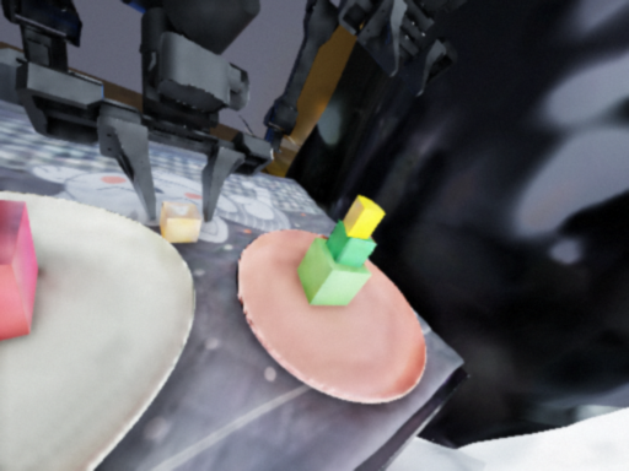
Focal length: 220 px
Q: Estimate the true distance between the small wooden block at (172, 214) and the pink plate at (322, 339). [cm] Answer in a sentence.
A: The estimated distance from the pink plate at (322, 339) to the small wooden block at (172, 214) is 17.7 cm.
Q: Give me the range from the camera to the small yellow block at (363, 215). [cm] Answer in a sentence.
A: From where the picture was taken, the small yellow block at (363, 215) is about 18.1 cm away.
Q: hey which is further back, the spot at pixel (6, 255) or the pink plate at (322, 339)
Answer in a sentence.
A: Looking at the spot at pixel (6, 255) and the pink plate at (322, 339), the one further back is the pink plate at (322, 339).
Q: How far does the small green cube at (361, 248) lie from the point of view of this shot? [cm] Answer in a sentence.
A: The image puts the small green cube at (361, 248) at a depth of 20.2 cm.
